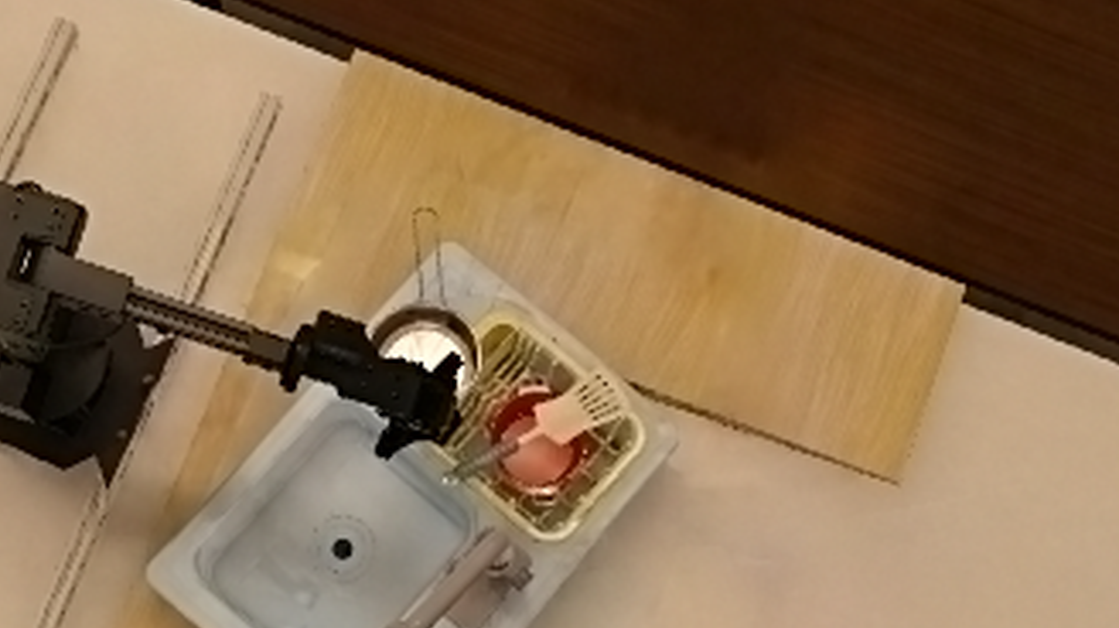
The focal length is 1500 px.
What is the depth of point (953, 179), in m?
1.50
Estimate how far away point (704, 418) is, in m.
1.42
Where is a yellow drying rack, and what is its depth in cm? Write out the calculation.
Pixel: (503, 325)
Endpoints: (435, 457), (543, 334)
Size in pixels = √((543 - 435)² + (457 - 334)²) = 164 px
Actual size ≈ 14.4 cm
Distance from the camera = focal length · actual size / size in pixels = 1500 · 14.4 / 164 = 131.7 cm
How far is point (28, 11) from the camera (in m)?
1.45
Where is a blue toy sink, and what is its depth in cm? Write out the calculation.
Pixel: (322, 517)
Endpoints: (294, 402), (538, 614)
Size in pixels = √((538 - 294)² + (614 - 402)²) = 323 px
Actual size ≈ 27.6 cm
Distance from the camera = focal length · actual size / size in pixels = 1500 · 27.6 / 323 = 128.2 cm
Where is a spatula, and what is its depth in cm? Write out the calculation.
Pixel: (557, 424)
Endpoints: (440, 476), (620, 385)
Size in pixels = √((620 - 440)² + (476 - 385)²) = 202 px
Actual size ≈ 17.6 cm
Distance from the camera = focal length · actual size / size in pixels = 1500 · 17.6 / 202 = 130.7 cm
